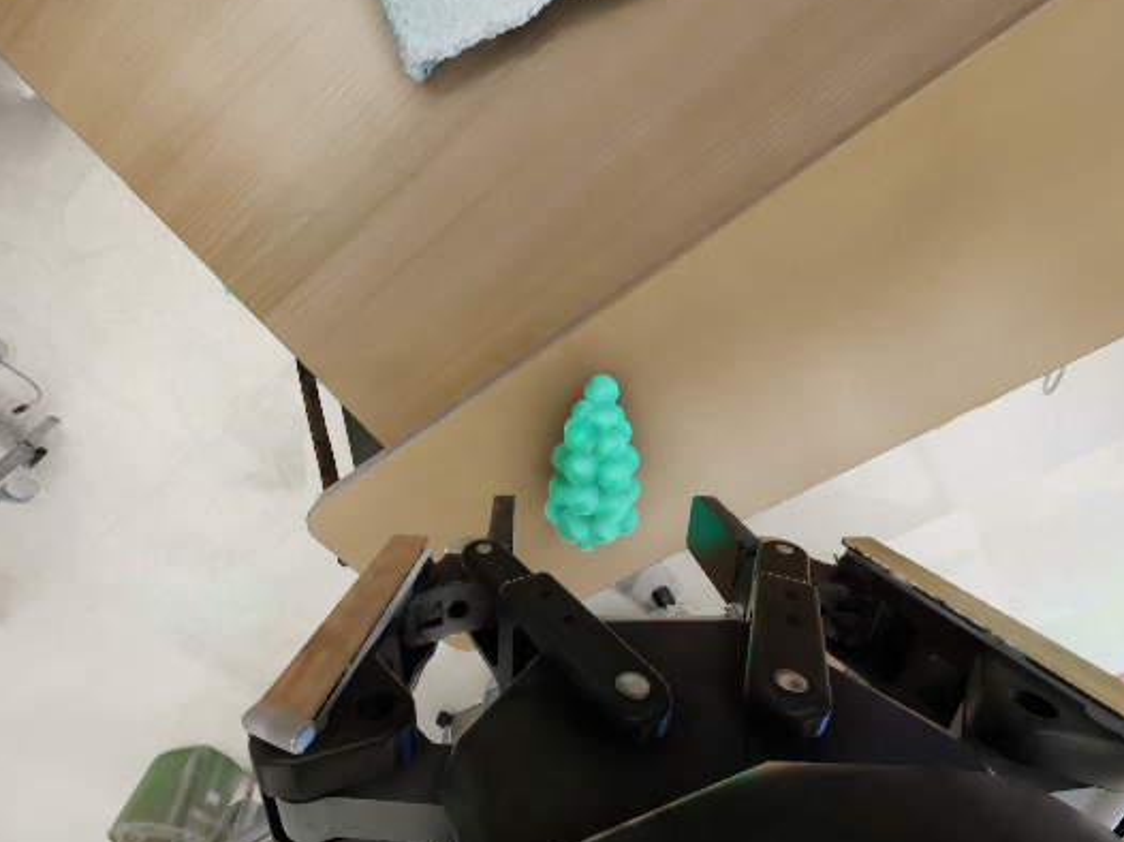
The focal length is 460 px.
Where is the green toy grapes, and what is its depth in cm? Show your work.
Location: (590, 516)
Endpoints: (588, 551), (600, 374)
Size in the image = √((600 − 588)² + (551 − 374)²) = 177 px
Actual size ≈ 8.5 cm
Depth = focal length × actual size ÷ size in the image = 460 × 8.5 ÷ 177 = 22.1 cm
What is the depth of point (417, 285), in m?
0.31
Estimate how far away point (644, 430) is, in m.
0.23
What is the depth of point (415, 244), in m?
0.29
